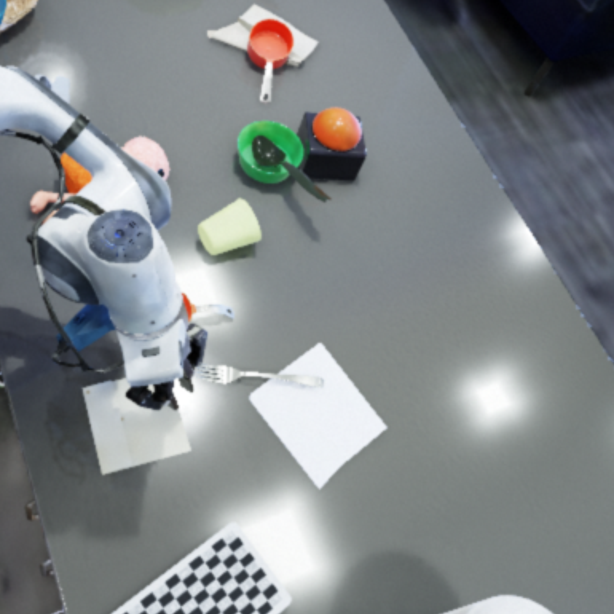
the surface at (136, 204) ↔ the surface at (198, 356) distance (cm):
25.6
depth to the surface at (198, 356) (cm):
107.3
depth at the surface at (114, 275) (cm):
81.6
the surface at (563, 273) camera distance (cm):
264.8
